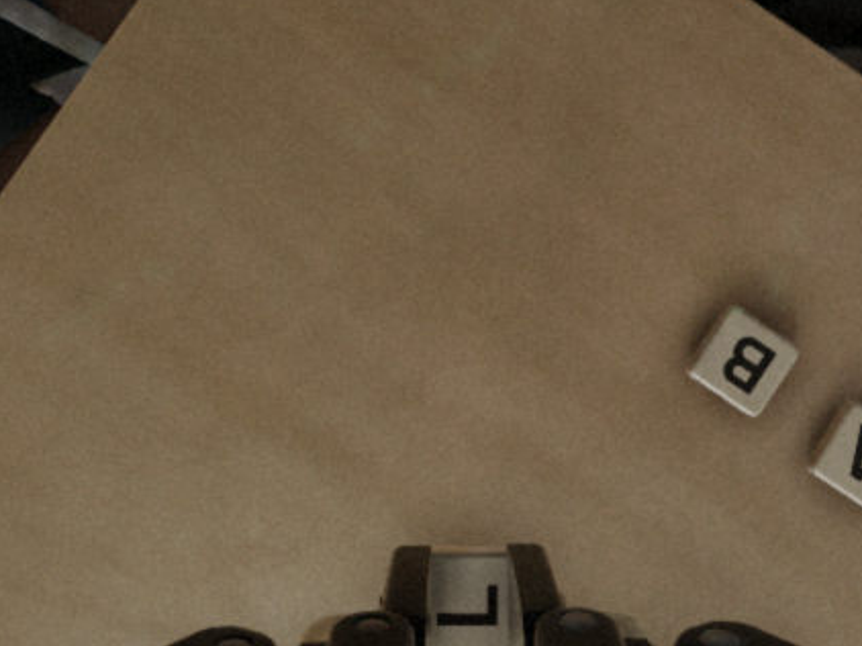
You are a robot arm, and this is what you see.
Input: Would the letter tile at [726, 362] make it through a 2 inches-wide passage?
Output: Yes.
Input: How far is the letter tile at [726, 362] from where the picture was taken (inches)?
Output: From the lens, the letter tile at [726, 362] is about 7.8 inches away.
